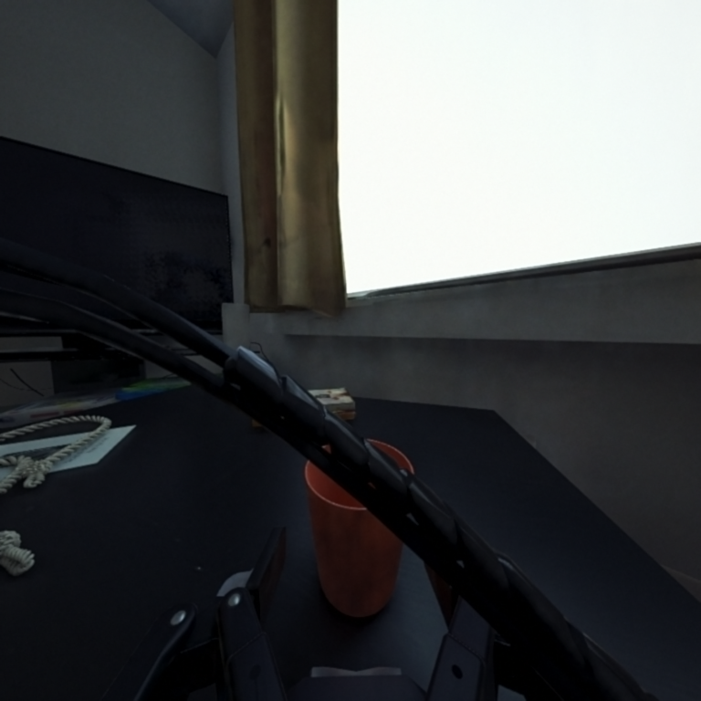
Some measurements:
the white printed card located at (88, 450) compared to the white rope located at (36, 467), nearer: white rope
which farther the spot at pixel (281, 414) or the spot at pixel (125, 465): spot at pixel (125, 465)
depth to the spot at pixel (124, 615) (millimeters): 133
